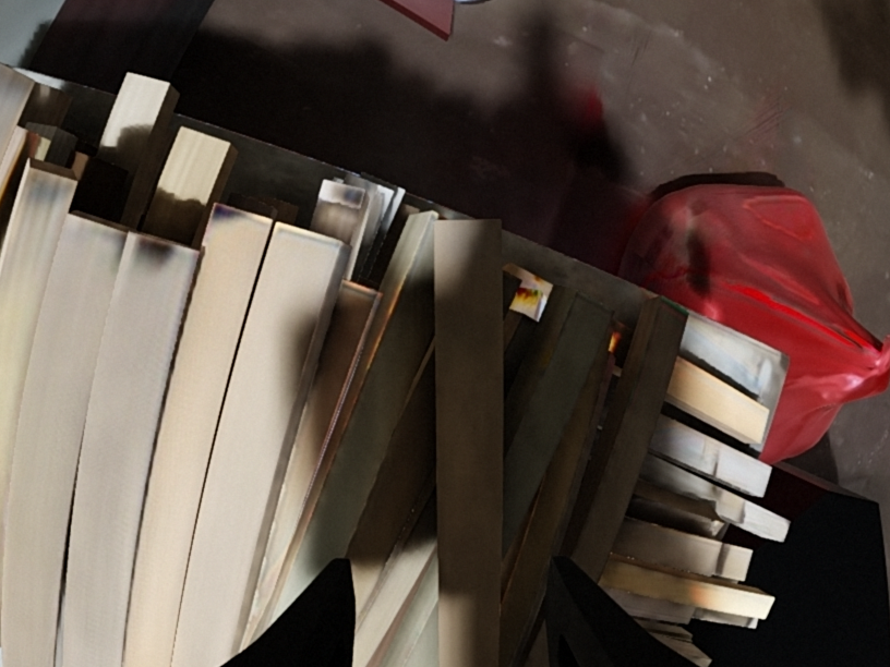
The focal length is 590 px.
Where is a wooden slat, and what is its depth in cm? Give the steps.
Pixel: (465, 481)
Edges: (436, 486), (502, 485)
Size in the image = √((502 - 436)² + (486 - 485)²) = 66 px
Physical size ≈ 1.6 cm
Distance = focal length × physical size / size in the image = 590 × 1.6 / 66 = 14.3 cm
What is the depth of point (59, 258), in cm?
11.2
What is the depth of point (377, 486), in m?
0.151
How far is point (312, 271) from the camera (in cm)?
12.9
